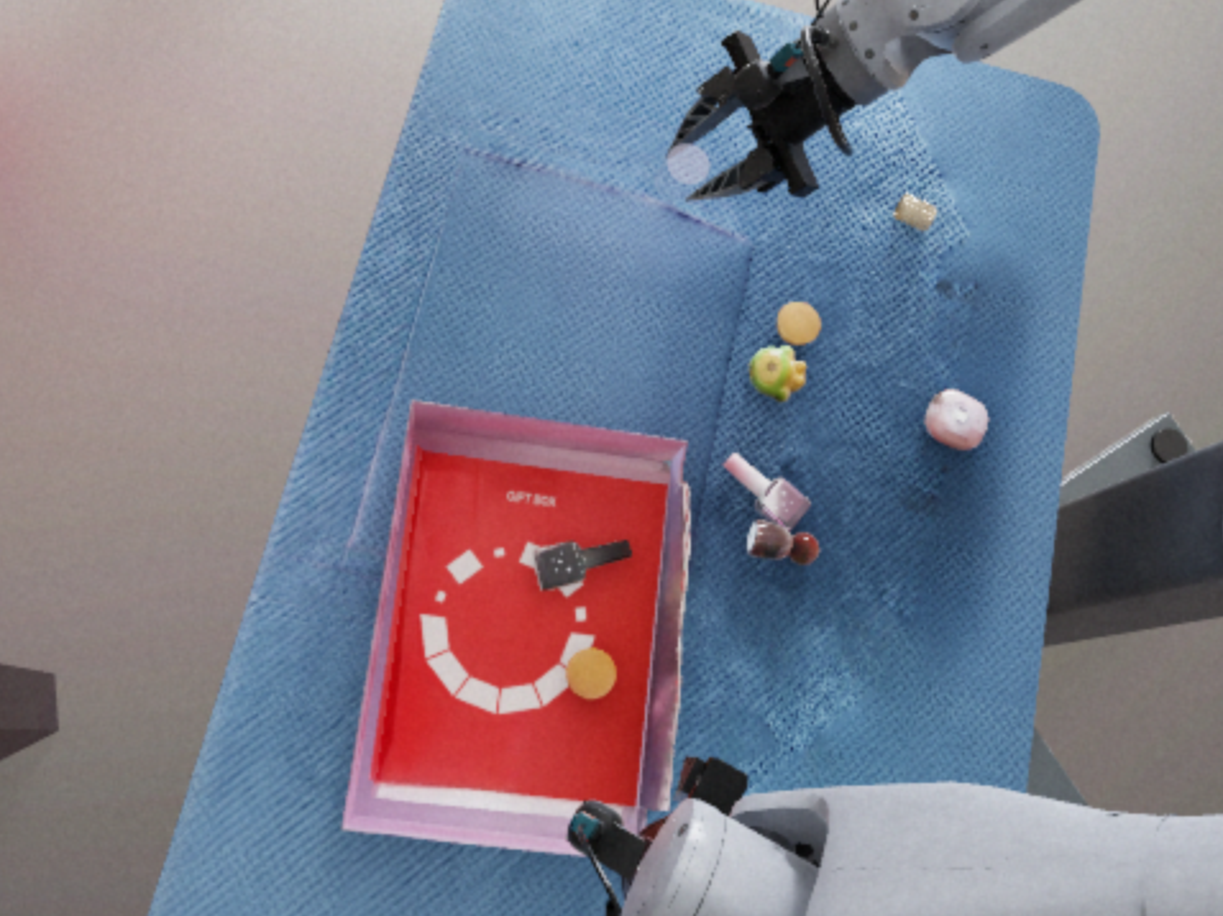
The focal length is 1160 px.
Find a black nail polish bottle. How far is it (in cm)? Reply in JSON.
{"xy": [569, 561], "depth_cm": 93.6}
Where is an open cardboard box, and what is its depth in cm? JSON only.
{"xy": [658, 740], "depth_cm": 90.7}
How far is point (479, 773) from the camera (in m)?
0.902
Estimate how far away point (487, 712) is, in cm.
91.5
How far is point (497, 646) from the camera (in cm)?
93.0
